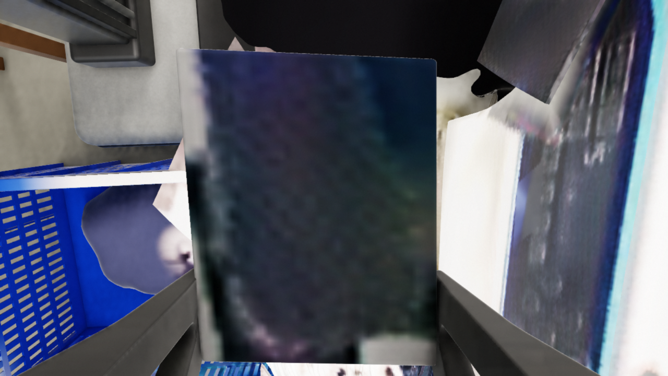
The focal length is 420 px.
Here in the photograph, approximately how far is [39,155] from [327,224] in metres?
1.22

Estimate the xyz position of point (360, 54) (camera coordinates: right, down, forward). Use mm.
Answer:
(19, -97, 302)

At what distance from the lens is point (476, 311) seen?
0.280ft

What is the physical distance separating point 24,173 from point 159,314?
1.07 metres

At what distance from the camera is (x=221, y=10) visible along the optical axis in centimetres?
84.3

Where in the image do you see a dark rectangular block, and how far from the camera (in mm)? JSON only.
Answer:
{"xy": [323, 209], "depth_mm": 98}

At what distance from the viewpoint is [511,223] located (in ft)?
0.71

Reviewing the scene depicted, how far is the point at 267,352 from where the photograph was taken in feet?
0.34

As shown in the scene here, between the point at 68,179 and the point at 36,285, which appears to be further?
the point at 36,285

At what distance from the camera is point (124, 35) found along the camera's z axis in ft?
2.44

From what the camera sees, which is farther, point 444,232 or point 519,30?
point 444,232

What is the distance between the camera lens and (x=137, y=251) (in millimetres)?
910

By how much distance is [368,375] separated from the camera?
1.138ft

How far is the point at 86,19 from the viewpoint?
2.067 ft

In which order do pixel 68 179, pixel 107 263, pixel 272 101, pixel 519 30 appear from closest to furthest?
1. pixel 272 101
2. pixel 519 30
3. pixel 68 179
4. pixel 107 263

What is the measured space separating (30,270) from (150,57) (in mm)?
549

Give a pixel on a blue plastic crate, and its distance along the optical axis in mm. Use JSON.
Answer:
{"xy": [112, 236], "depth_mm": 892}

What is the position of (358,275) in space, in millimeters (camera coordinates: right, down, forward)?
(6, 21, 101)

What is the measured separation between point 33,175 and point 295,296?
834mm

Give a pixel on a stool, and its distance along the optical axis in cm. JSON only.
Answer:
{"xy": [27, 44], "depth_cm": 78.1}
